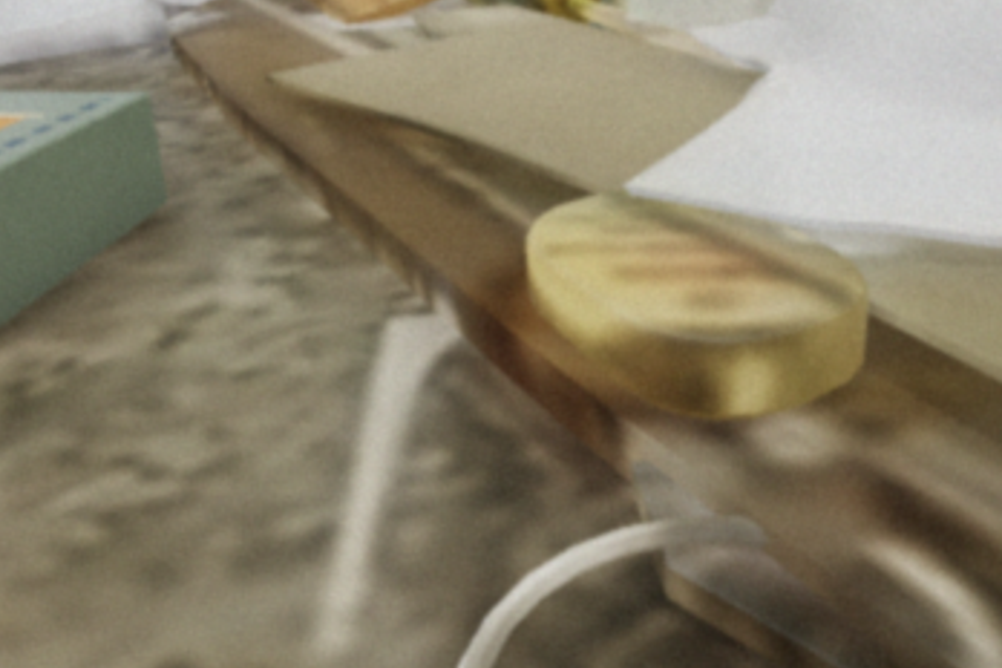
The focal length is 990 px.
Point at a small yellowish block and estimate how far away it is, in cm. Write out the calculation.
Pixel: (695, 300)
Edge pixels: (529, 278), (863, 344)
Size in the image = sqrt((863 - 529)^2 + (344 - 278)^2) = 340 px
Actual size ≈ 3.1 cm
Distance = focal length * actual size / size in the image = 990 * 3.1 / 340 = 9.0 cm
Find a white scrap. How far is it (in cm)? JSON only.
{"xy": [870, 61], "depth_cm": 13.8}
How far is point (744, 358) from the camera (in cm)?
7.9
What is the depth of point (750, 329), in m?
0.08
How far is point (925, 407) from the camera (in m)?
0.08
